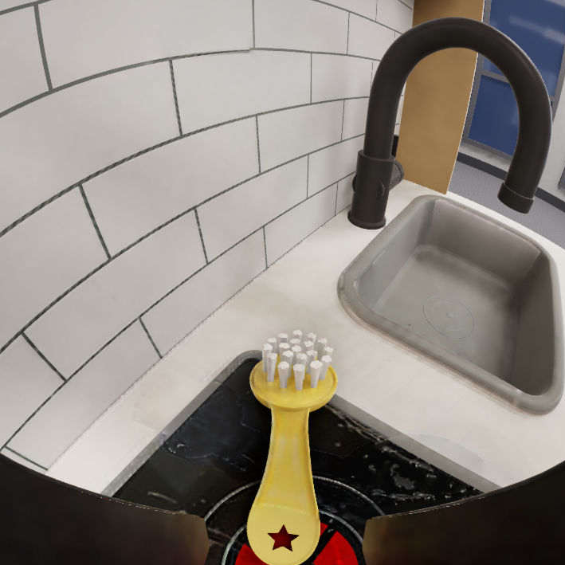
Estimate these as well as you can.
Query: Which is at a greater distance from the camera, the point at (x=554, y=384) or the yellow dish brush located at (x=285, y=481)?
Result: point at (x=554, y=384)
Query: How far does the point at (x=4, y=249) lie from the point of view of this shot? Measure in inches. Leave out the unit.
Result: 2.9
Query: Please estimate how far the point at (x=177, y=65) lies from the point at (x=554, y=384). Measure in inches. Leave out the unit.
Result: 10.6
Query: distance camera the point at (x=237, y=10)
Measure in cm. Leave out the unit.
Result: 10.3
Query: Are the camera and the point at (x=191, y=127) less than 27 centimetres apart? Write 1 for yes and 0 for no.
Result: 1
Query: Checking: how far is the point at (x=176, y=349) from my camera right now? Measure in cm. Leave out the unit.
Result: 17.0
